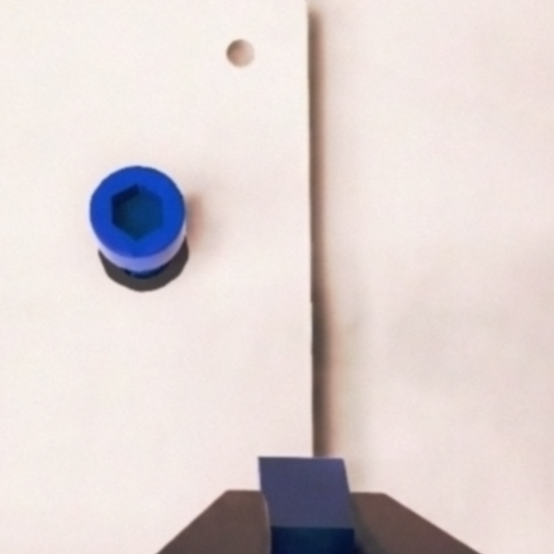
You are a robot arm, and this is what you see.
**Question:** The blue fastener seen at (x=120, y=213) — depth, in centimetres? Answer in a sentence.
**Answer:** Seen from the camera, the blue fastener seen at (x=120, y=213) lies at a depth of 13.8 centimetres.

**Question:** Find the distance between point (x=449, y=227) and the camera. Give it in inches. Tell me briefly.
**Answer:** The distance from the camera to point (x=449, y=227) is 6.4 inches.

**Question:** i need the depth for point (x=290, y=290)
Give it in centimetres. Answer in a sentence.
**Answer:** From the viewpoint of this photo, point (x=290, y=290) is 15.2 centimetres away.

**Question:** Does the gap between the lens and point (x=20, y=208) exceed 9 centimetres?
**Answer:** yes

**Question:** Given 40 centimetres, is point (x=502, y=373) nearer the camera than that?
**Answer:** yes

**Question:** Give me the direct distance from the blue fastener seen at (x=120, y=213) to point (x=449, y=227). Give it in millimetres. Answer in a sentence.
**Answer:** The distance from the blue fastener seen at (x=120, y=213) to point (x=449, y=227) is 53 millimetres.

